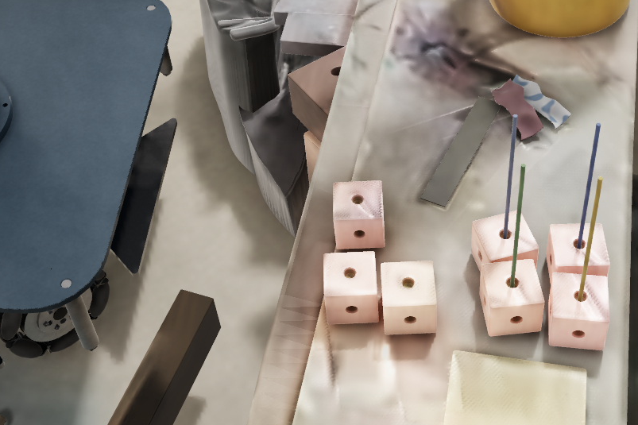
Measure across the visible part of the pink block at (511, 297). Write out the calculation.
True size ≈ 4.0 cm
Opposite edges: (508, 261), (515, 333)
Apparent size = sqrt((515 - 508)^2 + (333 - 261)^2) = 72 px
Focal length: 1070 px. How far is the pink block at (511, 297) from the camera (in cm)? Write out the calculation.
Depth = focal length * true size / apparent size = 1070 * 4.0 / 72 = 59.4 cm
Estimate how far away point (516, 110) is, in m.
0.70
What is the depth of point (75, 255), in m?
1.19
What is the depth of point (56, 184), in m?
1.26
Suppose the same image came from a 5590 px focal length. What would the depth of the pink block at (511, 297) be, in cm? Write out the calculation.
Depth = focal length * true size / apparent size = 5590 * 4.0 / 72 = 310.6 cm
